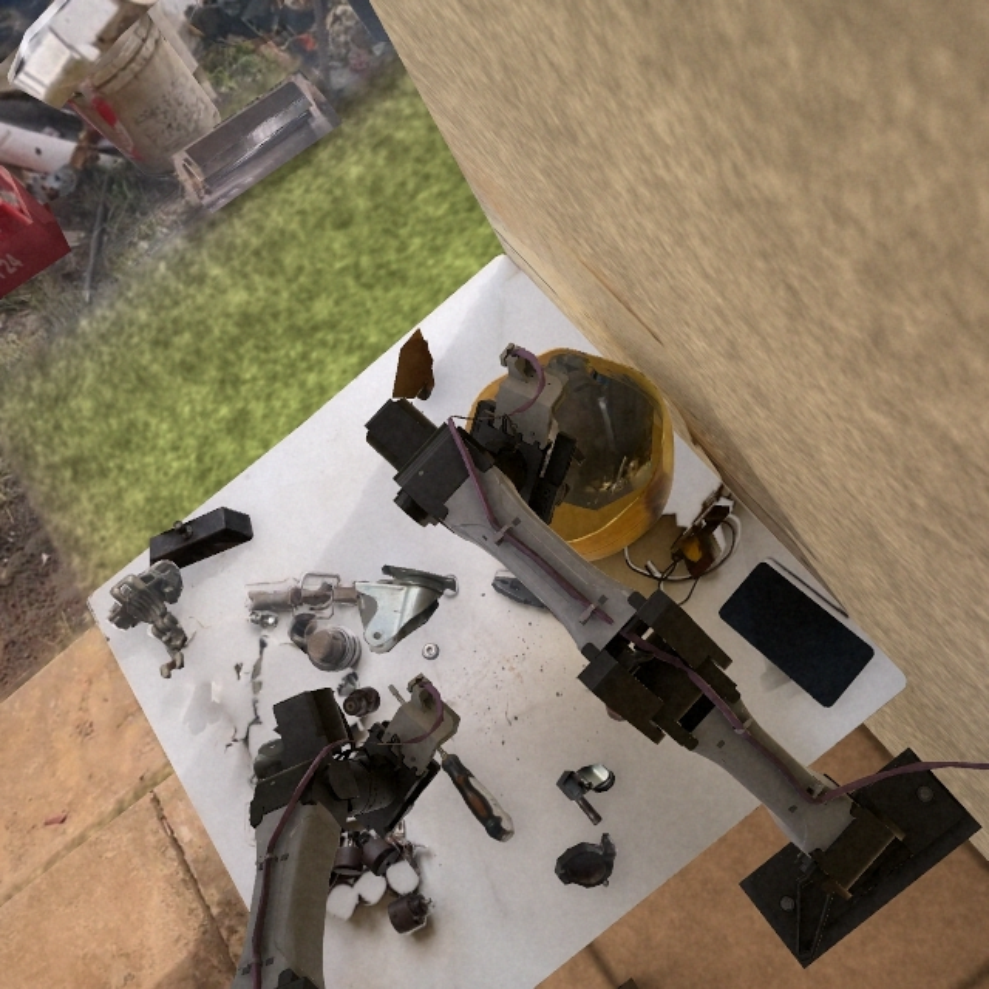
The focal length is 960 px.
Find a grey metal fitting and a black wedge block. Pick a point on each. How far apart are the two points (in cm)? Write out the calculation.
Grey metal fitting: pixel (147, 584), depth ≈ 127.6 cm
Black wedge block: pixel (217, 536), depth ≈ 127.4 cm
Difference in the image plane ≈ 11.3 cm
Depth difference = 127.6 − 127.4 = 0.2 cm
Total distance = √(difference in the image plane² + depth difference²) = √(11.3² + 0.2²) = 11.3 cm
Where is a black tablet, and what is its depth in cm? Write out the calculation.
Pixel: (764, 611)
Edges: (738, 586), (852, 681)
Size in the image = √((852 − 738)² + (681 − 586)²) = 148 px
Actual size ≈ 15.5 cm
Distance from the camera = focal length × actual size ÷ size in the image = 960 × 15.5 ÷ 148 = 100.5 cm
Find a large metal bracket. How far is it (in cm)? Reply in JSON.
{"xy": [388, 608], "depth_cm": 112.3}
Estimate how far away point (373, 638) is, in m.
1.11
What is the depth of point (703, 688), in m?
0.75
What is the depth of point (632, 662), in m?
0.71
